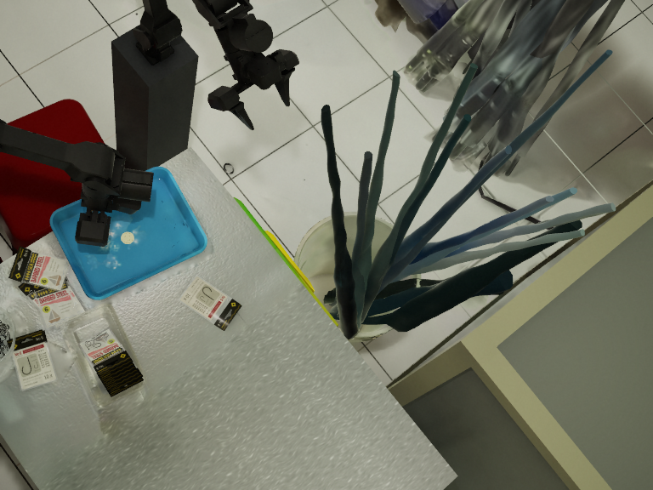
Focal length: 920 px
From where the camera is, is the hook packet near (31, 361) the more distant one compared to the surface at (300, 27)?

no

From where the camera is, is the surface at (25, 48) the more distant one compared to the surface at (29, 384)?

yes

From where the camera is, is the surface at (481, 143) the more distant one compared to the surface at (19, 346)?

yes

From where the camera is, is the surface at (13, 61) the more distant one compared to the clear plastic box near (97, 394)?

yes

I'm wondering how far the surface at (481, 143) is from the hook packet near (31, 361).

1.66 meters

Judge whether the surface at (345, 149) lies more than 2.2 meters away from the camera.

yes

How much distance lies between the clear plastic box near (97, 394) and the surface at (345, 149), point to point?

1.38 meters

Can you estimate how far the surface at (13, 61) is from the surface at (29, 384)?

1.37 meters

